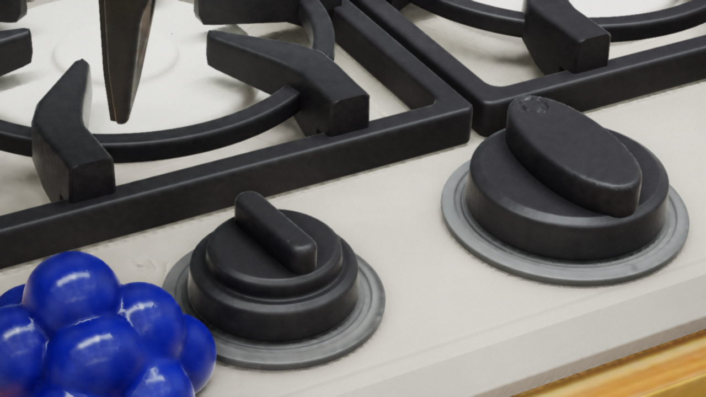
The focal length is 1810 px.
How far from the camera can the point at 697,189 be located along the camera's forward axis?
471mm

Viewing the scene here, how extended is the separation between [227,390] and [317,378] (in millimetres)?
20

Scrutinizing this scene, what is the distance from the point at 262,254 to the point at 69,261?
0.171ft

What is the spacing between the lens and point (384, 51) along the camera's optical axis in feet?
1.652

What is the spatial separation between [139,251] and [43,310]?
0.068m

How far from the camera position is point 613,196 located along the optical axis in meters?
0.430

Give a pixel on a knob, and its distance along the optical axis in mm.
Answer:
[290, 289], 402 mm

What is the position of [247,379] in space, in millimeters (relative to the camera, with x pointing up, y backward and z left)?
(-40, -398, 23)

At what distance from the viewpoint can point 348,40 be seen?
0.520 meters

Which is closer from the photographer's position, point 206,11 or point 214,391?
point 214,391

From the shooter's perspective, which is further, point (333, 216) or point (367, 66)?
point (367, 66)

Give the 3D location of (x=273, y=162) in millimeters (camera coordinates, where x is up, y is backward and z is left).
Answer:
(9, -453, 20)

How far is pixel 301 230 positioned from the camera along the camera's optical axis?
0.407 meters

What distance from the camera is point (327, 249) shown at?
1.352 feet

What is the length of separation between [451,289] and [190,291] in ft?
0.206

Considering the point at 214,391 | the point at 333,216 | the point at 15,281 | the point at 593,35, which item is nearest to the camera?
the point at 214,391

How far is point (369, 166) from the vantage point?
1.543ft

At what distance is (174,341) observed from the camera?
1.245ft
